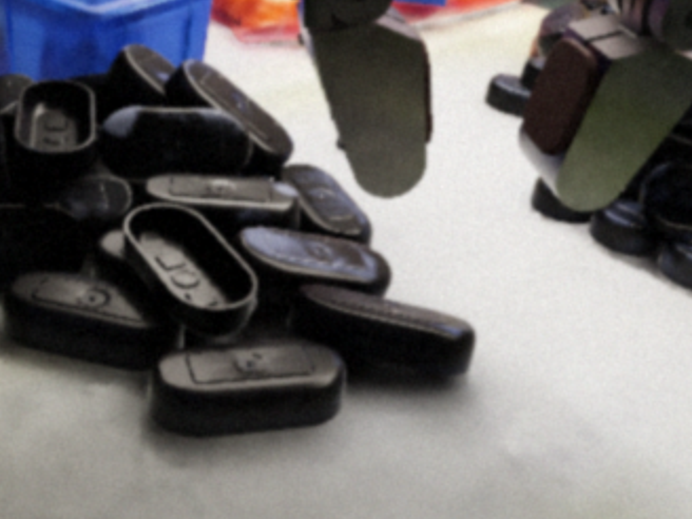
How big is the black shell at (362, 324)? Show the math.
True span ≈ 5.6 cm
Endpoints: (291, 308), (474, 350)
Span in pixels = √((474 − 291)² + (350 − 308)²) = 188 px
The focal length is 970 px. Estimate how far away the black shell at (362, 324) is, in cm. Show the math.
Depth = focal length × true span ÷ span in pixels = 970 × 5.6 ÷ 188 = 28.9 cm
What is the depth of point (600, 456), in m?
0.272
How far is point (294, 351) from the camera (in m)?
0.280
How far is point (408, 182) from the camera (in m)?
0.272
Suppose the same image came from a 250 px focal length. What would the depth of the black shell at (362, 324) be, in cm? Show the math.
Depth = focal length × true span ÷ span in pixels = 250 × 5.6 ÷ 188 = 7.4 cm
